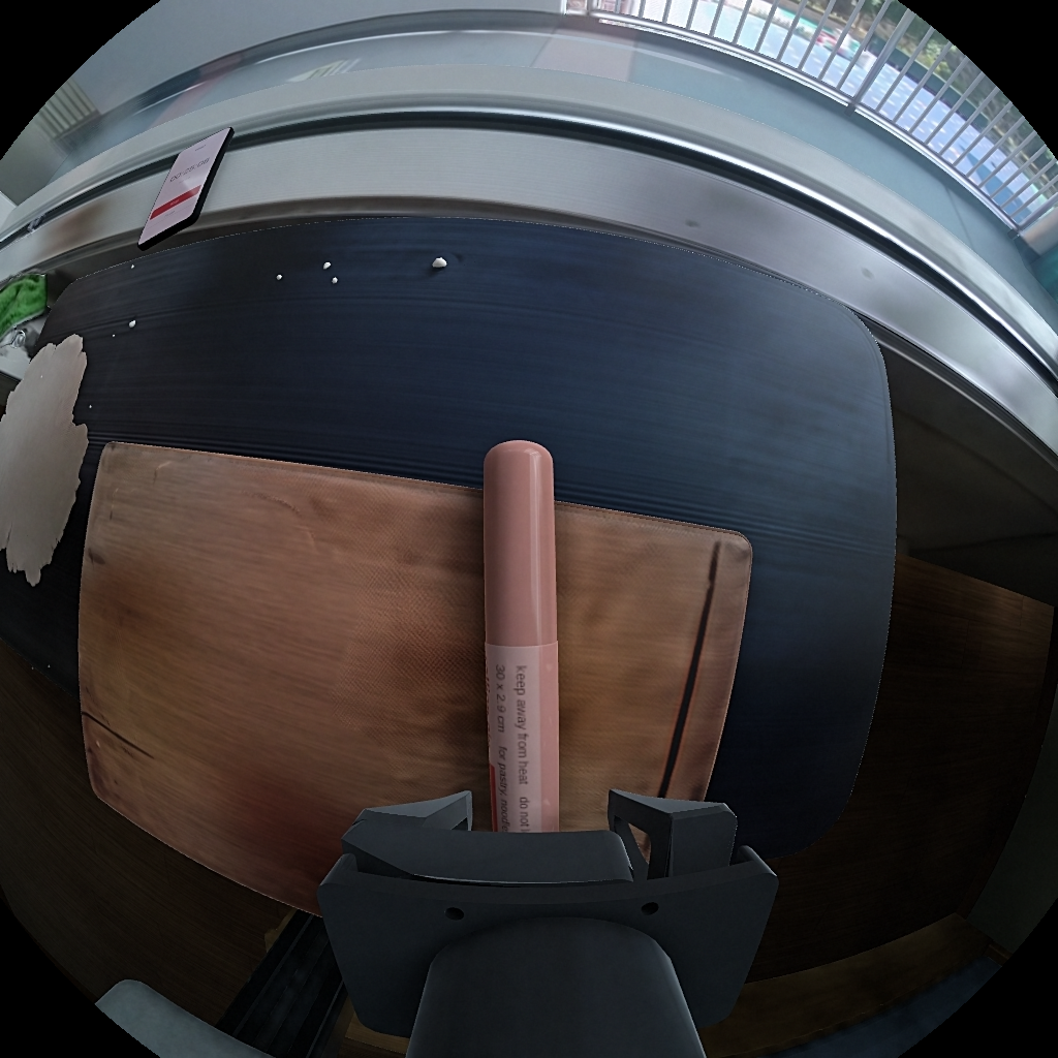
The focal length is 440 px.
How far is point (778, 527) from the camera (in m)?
0.22
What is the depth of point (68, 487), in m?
0.21
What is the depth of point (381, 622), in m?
0.19
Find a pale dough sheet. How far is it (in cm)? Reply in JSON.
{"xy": [29, 539], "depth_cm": 20.9}
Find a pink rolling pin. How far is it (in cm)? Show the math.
Location: (529, 643)
Edges: (485, 637), (556, 635)
Apparent span = √((556 − 485)² + (637 − 635)²) = 71 px
True span ≈ 2.8 cm
Distance = focal length × true span / apparent span = 440 × 2.8 / 71 = 17.4 cm
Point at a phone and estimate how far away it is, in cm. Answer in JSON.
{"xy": [198, 163], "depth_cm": 24.1}
